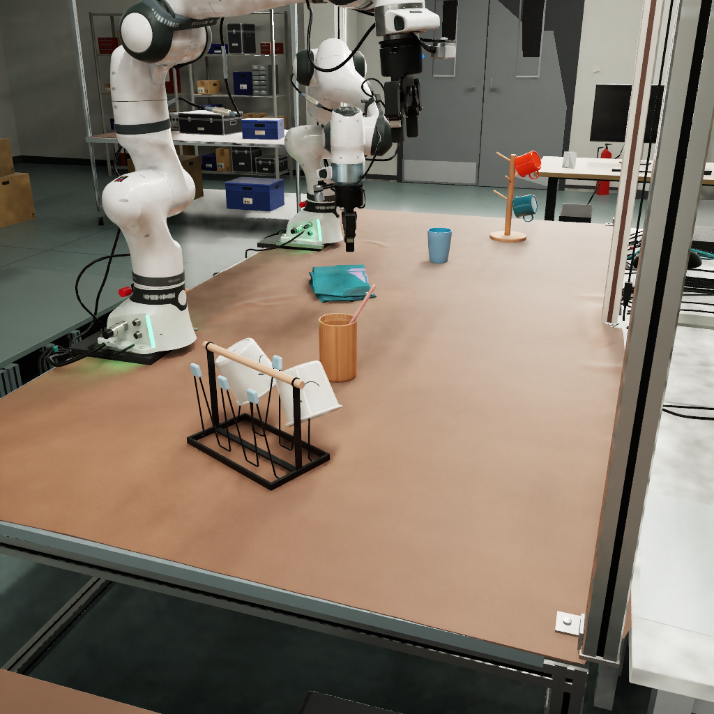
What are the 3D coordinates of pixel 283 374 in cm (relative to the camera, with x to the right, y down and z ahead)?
(-11.6, 2.7, 116.4)

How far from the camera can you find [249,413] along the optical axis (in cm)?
142.3

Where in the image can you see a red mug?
[526,161]

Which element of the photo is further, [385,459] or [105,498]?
[385,459]

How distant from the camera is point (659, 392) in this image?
709 millimetres

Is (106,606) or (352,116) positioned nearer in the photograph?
(352,116)

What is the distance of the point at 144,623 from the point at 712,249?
7.095 feet

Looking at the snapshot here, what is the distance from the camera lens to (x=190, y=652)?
1870 millimetres

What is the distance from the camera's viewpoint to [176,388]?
5.006ft

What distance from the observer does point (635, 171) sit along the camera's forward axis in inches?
68.73

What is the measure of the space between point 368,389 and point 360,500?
1.342 ft

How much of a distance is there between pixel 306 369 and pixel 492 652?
52.1 cm

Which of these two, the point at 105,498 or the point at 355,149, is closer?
the point at 105,498

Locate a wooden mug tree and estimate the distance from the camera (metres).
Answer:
(516, 236), 2.728 metres

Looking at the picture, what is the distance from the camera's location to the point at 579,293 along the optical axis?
6.965ft

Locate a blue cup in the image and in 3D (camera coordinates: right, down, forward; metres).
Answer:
(438,247), at (0.263, -0.353, 2.399)

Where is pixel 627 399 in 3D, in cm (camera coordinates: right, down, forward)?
(26.3, 4.1, 72.2)

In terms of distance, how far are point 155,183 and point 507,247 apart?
1.453m

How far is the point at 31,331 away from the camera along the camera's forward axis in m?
2.420

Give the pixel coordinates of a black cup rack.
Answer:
(256, 367)

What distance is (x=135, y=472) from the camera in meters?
1.223

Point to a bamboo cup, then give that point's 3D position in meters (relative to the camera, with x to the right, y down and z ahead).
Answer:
(335,335), at (-0.043, -0.045, 1.509)
